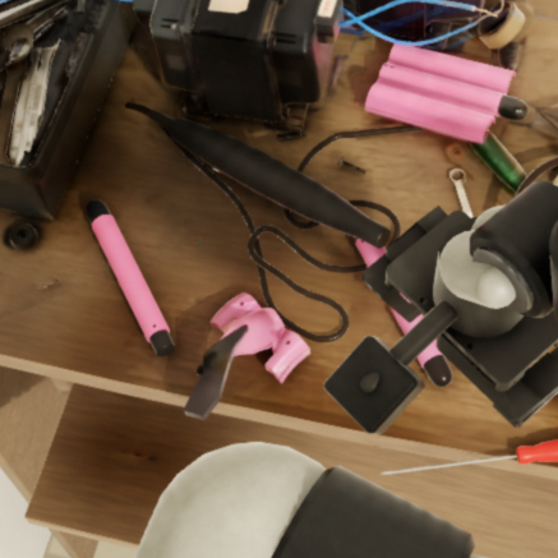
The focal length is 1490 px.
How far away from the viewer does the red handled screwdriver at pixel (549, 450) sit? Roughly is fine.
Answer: 4 feet.
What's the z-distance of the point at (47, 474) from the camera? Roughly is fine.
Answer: 4 feet.
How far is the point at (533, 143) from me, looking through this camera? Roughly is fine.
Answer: 4 feet.
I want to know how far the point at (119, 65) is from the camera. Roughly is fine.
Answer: 4 feet.
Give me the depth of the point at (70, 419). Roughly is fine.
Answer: 4 feet.
